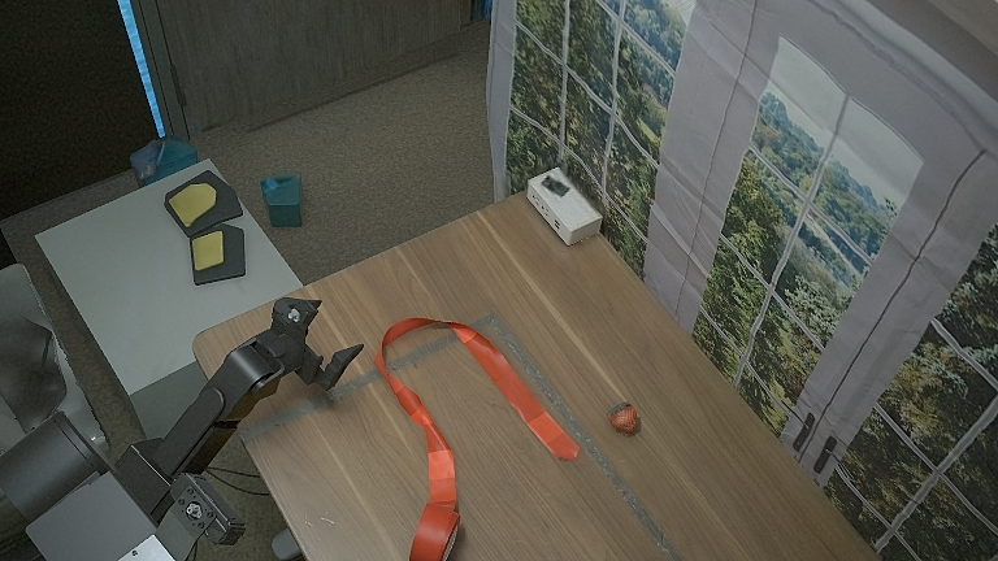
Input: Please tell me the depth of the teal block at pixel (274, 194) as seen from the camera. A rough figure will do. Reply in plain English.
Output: Looking through the camera, the teal block at pixel (274, 194) is about 10ft away.
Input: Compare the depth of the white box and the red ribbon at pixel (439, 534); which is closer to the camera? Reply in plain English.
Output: Weighing the white box against the red ribbon at pixel (439, 534) for camera distance, the nearer is the red ribbon.
